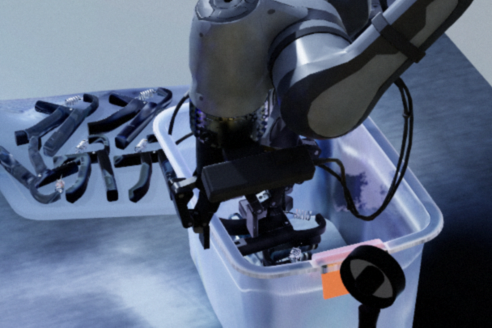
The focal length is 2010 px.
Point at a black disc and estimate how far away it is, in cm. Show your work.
Position in the image: (373, 268)
Edge pixels: (362, 245), (383, 308)
Size in pixels = √((383 - 362)² + (308 - 245)²) = 66 px
Physical size ≈ 7.6 cm
Depth = focal length × physical size / size in pixels = 2010 × 7.6 / 66 = 231.5 cm
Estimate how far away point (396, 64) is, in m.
2.121
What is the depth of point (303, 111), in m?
2.118
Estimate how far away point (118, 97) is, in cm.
301.9
